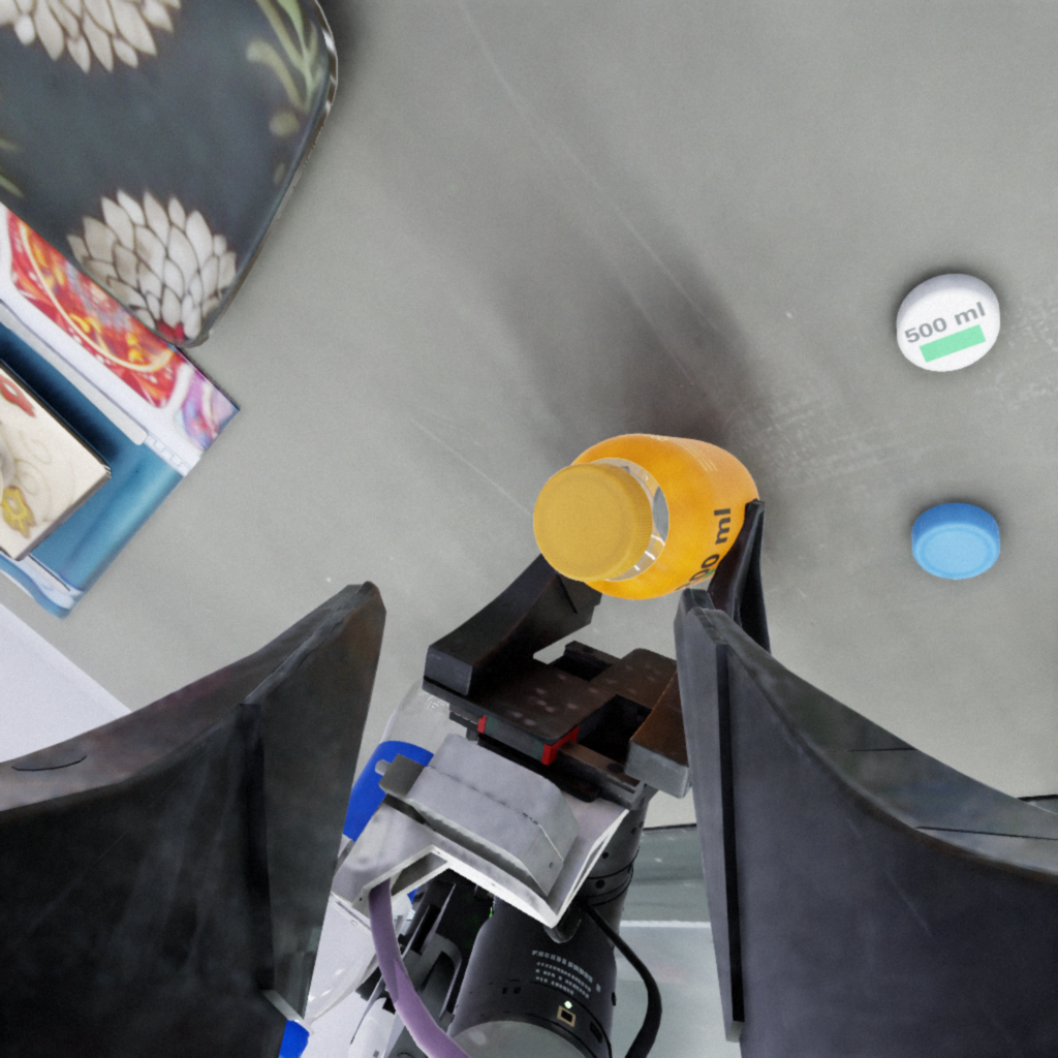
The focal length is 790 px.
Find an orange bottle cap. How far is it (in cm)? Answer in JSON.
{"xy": [604, 538], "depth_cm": 25.4}
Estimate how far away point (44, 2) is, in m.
0.33
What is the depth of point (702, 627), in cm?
12.4
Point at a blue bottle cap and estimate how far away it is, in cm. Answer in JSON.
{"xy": [954, 541], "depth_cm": 32.6}
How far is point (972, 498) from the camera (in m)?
0.33
